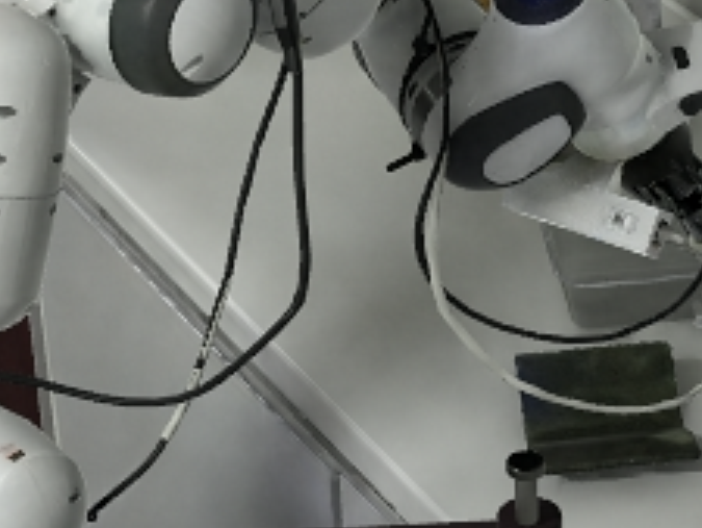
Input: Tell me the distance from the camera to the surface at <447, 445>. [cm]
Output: 240 centimeters
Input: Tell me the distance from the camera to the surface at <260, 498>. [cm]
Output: 263 centimeters
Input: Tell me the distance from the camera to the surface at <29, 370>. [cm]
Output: 310 centimeters
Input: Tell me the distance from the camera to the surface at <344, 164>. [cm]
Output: 276 centimeters
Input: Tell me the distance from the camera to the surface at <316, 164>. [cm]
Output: 276 centimeters
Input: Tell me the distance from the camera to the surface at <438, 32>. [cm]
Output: 230 centimeters
